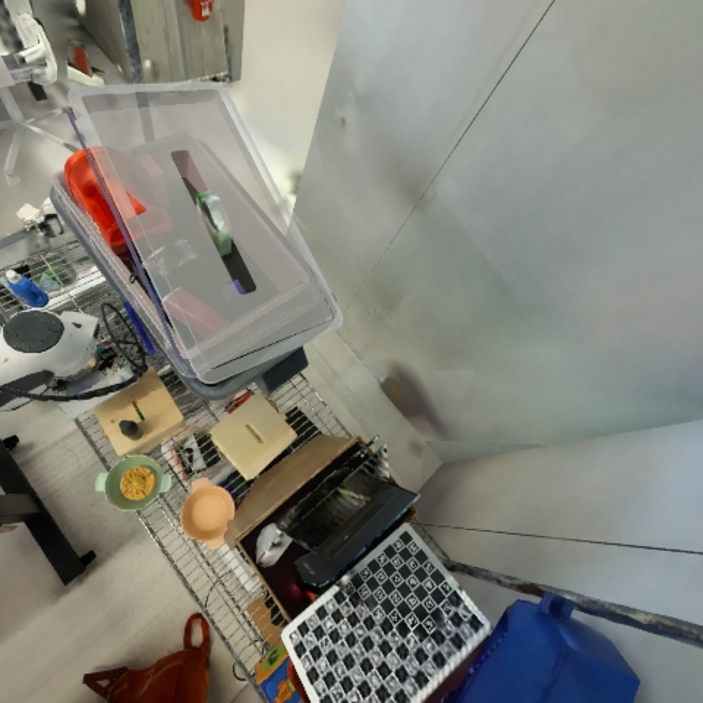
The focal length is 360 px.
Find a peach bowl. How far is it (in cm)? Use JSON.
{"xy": [211, 513], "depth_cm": 85.5}
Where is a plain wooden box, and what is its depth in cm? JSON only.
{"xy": [255, 426], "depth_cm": 85.4}
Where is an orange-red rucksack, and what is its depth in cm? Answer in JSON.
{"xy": [154, 686], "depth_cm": 108.4}
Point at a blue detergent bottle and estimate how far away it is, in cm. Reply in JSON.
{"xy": [28, 295], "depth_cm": 87.7}
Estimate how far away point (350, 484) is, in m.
0.705
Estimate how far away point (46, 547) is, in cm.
126.3
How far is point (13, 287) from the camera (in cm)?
85.5
